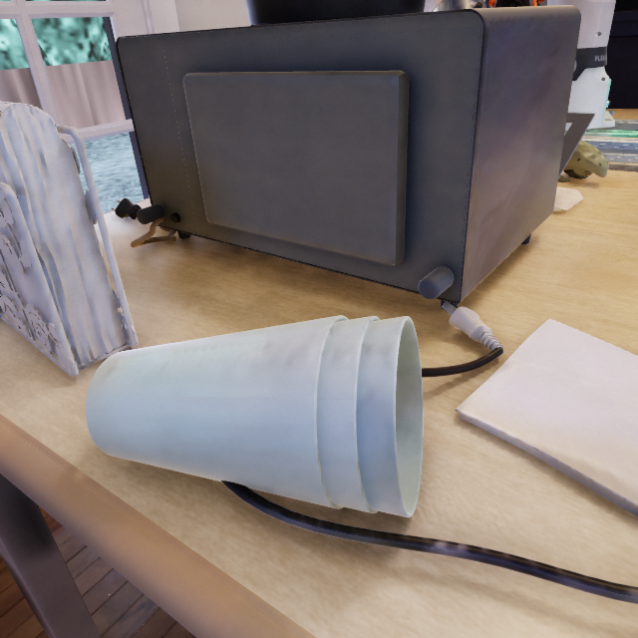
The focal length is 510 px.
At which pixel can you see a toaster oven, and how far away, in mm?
(320, 153), 369 mm

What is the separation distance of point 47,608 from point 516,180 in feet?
2.56

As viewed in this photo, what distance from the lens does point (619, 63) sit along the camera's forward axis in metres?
1.38

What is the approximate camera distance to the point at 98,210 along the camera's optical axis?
325 mm

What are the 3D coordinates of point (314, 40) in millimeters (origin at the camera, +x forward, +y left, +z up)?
(350, 3, 191)

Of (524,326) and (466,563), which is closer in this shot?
(466,563)

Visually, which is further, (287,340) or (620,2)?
(620,2)

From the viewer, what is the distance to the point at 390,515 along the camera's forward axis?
0.24 metres

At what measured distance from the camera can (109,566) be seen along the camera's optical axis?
1.24 metres

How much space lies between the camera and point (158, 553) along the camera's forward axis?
0.23 m

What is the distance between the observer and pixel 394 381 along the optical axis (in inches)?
7.61

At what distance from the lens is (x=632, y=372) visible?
31.5cm

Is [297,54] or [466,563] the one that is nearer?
[466,563]

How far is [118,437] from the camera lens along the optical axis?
0.808ft

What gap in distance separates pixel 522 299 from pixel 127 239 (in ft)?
1.43

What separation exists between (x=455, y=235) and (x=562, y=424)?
14.0cm

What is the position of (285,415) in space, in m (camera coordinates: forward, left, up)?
(0.204, 0.013, -0.038)

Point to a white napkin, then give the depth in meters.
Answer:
(566, 415), 0.281 meters

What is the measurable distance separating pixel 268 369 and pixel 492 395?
6.03 inches
